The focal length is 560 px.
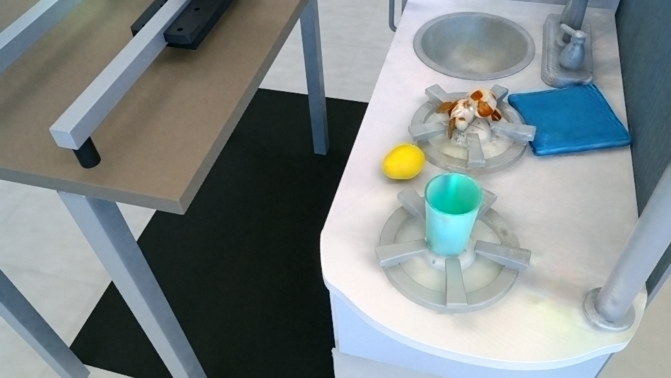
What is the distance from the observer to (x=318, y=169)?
130.7 cm

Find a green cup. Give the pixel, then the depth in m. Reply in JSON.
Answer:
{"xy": [455, 191], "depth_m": 0.495}

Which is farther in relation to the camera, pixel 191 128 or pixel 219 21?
pixel 219 21

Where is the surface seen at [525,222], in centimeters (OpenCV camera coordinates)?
(18.8, 3.3, 54.8)

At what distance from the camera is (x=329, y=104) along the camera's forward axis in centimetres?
146.8

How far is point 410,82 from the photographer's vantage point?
0.707 m

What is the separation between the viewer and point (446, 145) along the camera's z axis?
0.623 metres

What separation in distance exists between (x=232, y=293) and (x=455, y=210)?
2.243ft

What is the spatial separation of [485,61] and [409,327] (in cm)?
47.9

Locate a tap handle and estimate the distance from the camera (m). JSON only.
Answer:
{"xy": [567, 62], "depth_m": 0.676}

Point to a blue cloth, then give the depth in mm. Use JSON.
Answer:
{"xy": [575, 125], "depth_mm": 626}

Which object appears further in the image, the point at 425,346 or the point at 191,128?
the point at 191,128

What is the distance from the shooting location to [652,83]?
1.891 feet

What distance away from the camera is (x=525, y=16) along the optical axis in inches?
31.36

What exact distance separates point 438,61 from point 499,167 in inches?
10.87

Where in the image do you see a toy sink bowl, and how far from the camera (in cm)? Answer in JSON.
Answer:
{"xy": [460, 55], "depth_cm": 82.3}

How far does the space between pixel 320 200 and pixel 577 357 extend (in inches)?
32.60

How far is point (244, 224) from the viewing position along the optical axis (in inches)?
47.50

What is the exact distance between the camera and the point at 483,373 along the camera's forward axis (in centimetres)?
65.1

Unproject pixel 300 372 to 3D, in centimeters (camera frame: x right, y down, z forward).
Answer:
(-6.1, 32.1, 97.4)

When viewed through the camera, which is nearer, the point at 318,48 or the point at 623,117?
the point at 623,117
